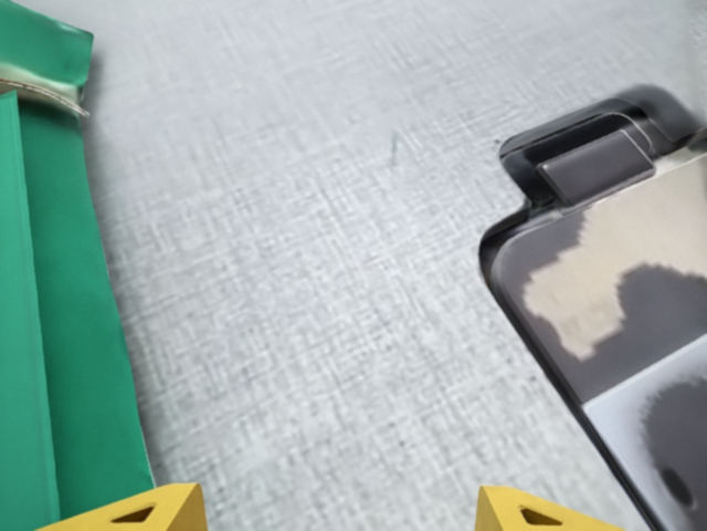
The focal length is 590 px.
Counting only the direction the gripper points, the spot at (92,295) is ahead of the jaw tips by 8.9 centimeters.
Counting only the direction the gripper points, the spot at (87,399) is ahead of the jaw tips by 5.9 centimeters.
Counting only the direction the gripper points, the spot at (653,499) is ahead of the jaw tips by 5.6 centimeters.
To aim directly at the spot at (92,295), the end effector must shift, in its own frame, down.
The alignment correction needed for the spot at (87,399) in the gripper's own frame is 7.1 centimeters left and 2.6 centimeters down.
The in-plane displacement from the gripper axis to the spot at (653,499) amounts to 8.7 centimeters right and 5.7 centimeters down.
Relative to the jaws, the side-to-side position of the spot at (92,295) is 7.9 centimeters left.
